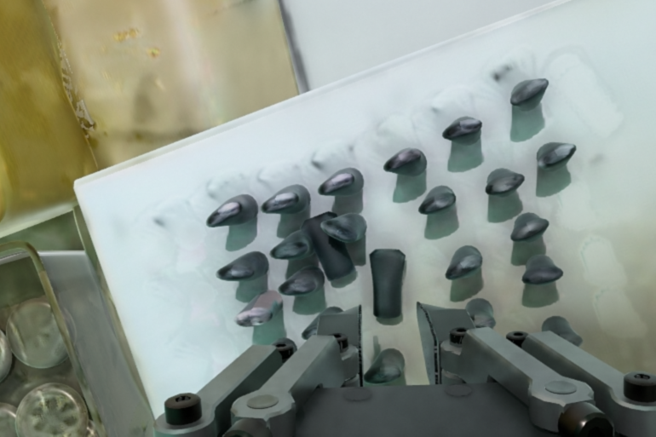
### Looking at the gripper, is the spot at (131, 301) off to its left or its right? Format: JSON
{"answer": "left"}

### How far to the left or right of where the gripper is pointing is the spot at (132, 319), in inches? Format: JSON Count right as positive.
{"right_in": -3.9}

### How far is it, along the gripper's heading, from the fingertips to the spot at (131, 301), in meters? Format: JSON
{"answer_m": 0.047}

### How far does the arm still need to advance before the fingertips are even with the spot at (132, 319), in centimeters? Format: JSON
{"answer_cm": 4.7}

